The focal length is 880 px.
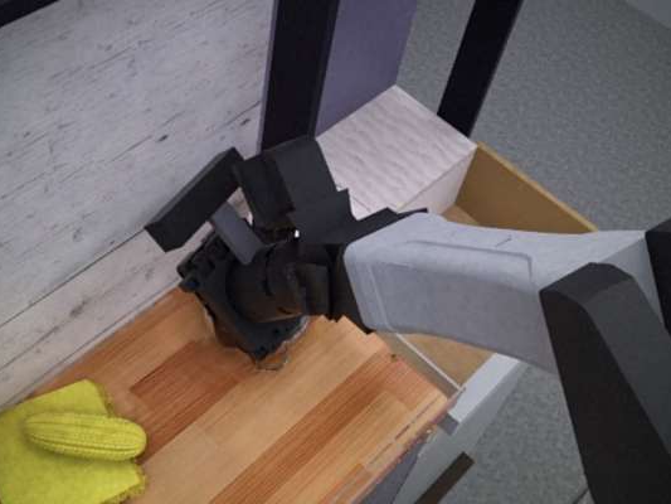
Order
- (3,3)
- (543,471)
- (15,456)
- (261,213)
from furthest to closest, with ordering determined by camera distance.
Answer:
1. (543,471)
2. (15,456)
3. (261,213)
4. (3,3)

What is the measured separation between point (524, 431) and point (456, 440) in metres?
0.76

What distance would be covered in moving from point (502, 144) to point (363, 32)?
1.45 m

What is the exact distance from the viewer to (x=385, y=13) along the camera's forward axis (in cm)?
92.9

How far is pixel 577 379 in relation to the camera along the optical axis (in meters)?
0.35

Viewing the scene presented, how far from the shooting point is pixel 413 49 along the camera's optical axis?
97.53 inches

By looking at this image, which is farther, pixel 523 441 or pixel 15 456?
pixel 523 441

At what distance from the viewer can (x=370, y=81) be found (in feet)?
3.31

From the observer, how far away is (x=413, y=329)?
49.4 centimetres

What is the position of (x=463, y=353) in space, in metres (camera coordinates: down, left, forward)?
(0.113, -0.142, 0.983)

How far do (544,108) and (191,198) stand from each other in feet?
6.34

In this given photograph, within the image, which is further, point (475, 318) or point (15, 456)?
point (15, 456)

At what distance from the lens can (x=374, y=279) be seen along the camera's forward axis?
501 millimetres

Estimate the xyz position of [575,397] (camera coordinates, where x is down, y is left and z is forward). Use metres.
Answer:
(0.059, -0.097, 0.360)

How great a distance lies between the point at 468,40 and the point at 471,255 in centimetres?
57.8

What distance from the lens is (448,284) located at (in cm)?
44.8

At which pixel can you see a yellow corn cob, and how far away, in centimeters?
(72,431), 69.3 centimeters

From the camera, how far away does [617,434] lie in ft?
1.14
